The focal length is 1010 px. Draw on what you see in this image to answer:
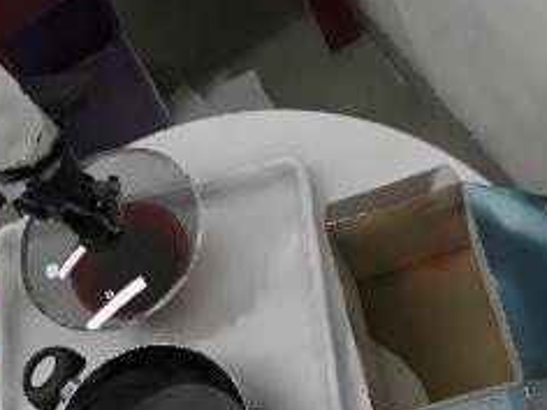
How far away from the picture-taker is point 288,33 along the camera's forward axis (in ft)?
7.899

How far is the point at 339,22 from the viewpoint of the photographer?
88.94 inches

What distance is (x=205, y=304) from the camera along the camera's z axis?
130.6cm

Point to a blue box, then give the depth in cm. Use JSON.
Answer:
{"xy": [471, 381], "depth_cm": 117.1}

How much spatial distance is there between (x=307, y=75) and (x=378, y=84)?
173mm

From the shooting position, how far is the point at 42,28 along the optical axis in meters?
2.267

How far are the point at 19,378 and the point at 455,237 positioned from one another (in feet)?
1.959

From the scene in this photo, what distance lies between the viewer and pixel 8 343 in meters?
1.344

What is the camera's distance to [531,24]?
138.7 cm

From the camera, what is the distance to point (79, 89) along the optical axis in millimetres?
1093

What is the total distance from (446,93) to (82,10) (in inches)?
32.42

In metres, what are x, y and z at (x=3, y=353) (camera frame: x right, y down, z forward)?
(-0.354, 0.195, 1.329)

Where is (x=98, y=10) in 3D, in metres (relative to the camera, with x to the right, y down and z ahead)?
(-0.385, -0.428, 2.277)

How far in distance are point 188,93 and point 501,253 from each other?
144.2 cm

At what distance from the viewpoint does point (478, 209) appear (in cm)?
109.4
